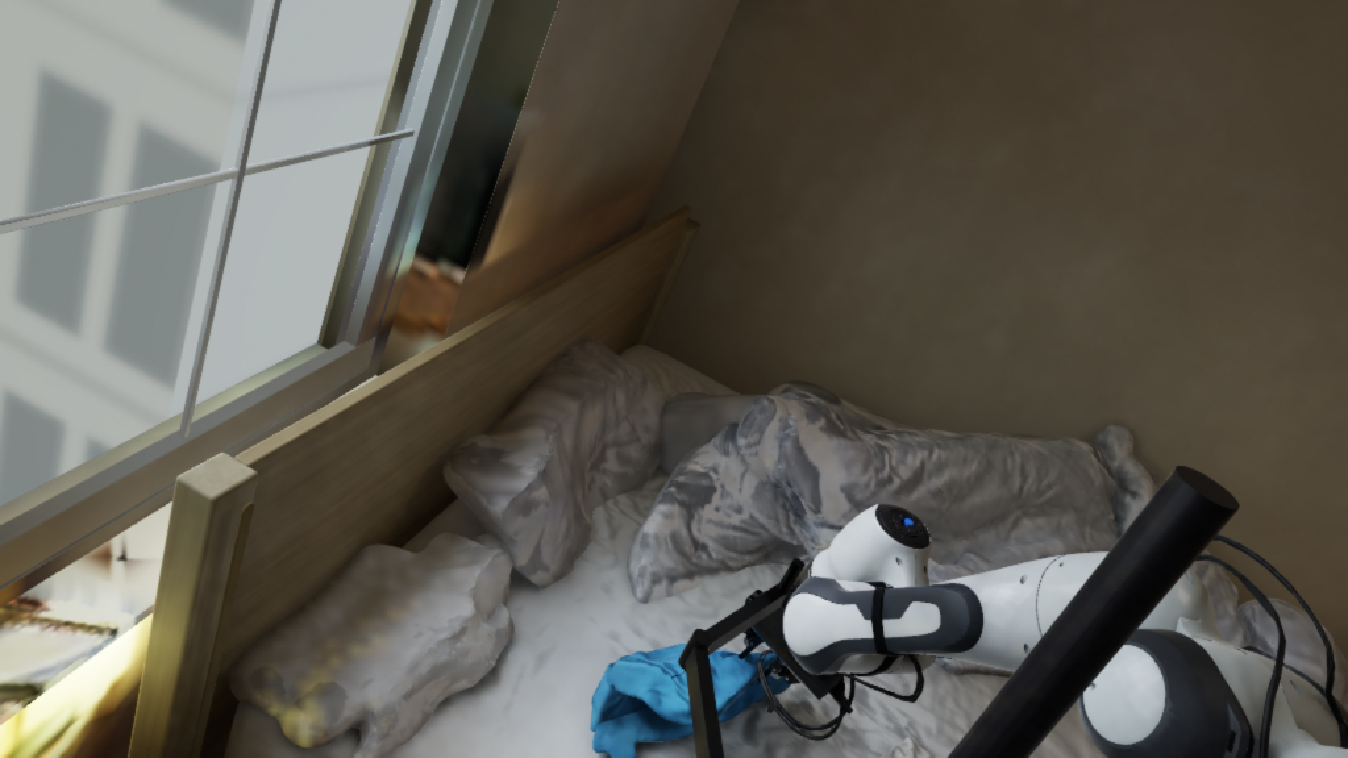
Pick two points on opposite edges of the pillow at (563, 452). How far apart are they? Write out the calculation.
Physical size ≈ 25.1 cm
Endpoints: (514, 399), (607, 501)
Size in pixels = √((607 − 514)² + (501 − 399)²) = 138 px
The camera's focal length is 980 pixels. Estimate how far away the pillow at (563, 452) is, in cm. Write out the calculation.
Depth = focal length × physical size ÷ size in pixels = 980 × 25.1 ÷ 138 = 178.2 cm
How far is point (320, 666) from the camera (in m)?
1.16
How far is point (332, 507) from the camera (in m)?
1.19
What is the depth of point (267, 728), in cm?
111.2
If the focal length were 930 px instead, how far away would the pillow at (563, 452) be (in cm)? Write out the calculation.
Depth = focal length × physical size ÷ size in pixels = 930 × 25.1 ÷ 138 = 169.2 cm
